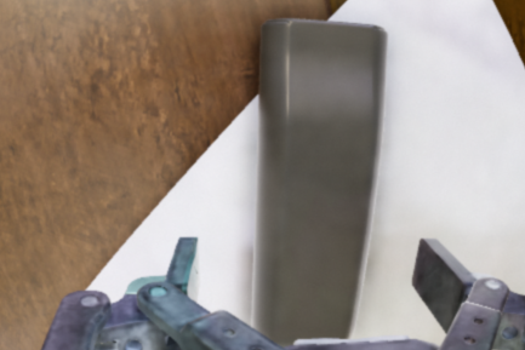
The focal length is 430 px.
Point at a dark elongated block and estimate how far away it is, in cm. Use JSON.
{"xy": [303, 279], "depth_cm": 18.6}
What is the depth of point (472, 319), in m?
0.093
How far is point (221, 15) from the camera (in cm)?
17.5
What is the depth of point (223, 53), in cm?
18.0
